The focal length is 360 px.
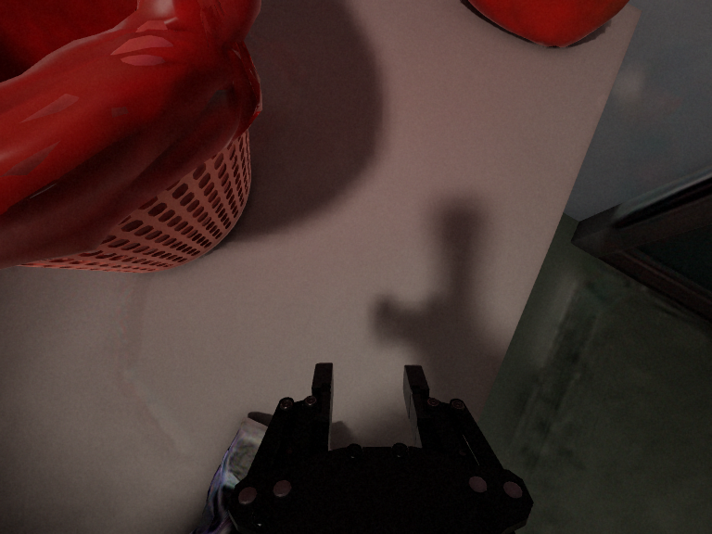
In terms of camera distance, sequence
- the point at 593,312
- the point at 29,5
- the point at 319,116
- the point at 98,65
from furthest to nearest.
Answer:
1. the point at 593,312
2. the point at 319,116
3. the point at 29,5
4. the point at 98,65

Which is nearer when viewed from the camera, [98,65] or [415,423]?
[98,65]

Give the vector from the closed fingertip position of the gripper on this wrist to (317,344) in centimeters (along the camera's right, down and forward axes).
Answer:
(-4.3, 2.0, 16.9)

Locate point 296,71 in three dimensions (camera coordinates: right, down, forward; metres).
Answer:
(-0.066, -0.216, 0.401)

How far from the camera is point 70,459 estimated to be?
1.016ft

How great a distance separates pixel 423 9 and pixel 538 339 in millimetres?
738

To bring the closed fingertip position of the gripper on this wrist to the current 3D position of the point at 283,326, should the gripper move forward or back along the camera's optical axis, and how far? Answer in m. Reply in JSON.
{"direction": "forward", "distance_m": 0.169}

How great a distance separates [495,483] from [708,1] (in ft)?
2.14

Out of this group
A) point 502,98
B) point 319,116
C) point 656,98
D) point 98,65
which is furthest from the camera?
point 656,98

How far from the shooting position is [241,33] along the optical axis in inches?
4.62

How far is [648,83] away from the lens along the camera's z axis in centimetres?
56.5

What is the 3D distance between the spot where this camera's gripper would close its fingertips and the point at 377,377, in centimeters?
17.9

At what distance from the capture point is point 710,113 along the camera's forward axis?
55.9 cm

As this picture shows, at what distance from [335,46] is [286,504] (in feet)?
1.46

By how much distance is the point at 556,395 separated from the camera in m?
0.84

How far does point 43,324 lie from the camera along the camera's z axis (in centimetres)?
32.4

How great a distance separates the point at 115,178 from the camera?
122 mm

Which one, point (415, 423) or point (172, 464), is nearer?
point (415, 423)

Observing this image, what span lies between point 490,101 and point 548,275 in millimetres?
616

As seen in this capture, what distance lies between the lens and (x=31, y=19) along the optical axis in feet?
0.91

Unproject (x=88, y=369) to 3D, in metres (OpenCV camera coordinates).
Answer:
(-0.239, 0.091, 0.323)

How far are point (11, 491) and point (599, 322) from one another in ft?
3.50

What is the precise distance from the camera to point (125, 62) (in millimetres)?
98

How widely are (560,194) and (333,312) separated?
287mm

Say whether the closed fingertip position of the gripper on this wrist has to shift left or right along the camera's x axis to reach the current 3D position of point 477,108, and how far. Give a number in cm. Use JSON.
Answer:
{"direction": "right", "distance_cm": 13.4}

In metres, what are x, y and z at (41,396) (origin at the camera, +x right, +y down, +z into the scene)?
(-0.274, 0.113, 0.315)

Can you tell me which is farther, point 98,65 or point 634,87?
point 634,87
